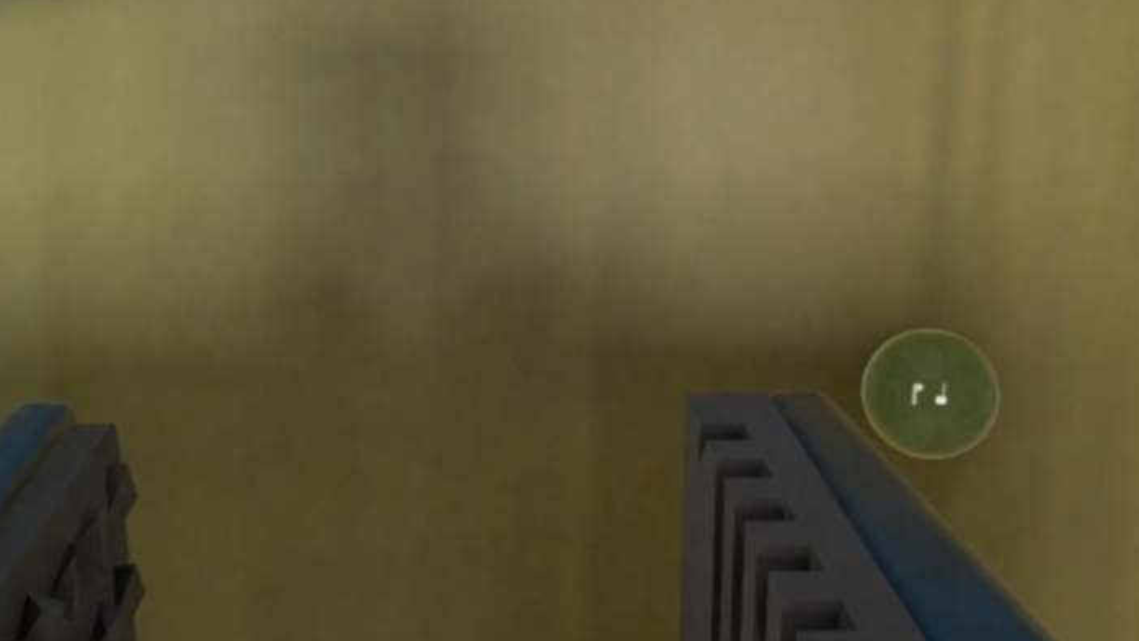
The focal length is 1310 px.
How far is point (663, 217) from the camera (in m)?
0.155
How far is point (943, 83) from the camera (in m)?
0.152
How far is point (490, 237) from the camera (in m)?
0.155
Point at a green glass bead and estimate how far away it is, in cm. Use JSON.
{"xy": [919, 393], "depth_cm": 14.1}
